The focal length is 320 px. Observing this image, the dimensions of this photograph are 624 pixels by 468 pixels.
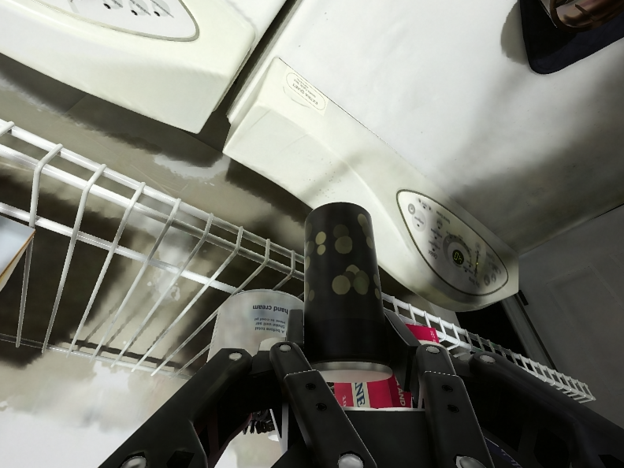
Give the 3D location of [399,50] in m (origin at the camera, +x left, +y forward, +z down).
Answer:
(-0.114, 0.424, -0.240)

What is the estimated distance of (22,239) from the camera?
0.201 metres

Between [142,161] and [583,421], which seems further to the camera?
[142,161]

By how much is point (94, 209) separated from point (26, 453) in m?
0.349

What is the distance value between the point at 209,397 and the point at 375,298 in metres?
0.088

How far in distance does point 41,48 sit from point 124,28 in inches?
2.88

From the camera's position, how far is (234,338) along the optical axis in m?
0.239

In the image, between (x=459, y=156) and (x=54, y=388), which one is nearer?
(x=54, y=388)

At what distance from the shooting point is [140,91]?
0.339 metres

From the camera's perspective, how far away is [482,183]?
581mm

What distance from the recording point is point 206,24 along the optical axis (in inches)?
13.97

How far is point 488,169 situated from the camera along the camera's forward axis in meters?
0.561

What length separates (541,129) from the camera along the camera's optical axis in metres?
0.510

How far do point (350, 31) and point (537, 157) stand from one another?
15.01 inches

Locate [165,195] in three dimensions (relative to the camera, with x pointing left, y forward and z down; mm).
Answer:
(105, 225, -27)

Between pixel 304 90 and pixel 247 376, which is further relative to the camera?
pixel 304 90

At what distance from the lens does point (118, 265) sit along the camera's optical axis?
1.652ft

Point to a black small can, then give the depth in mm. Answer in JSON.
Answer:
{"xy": [332, 325], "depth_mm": 142}
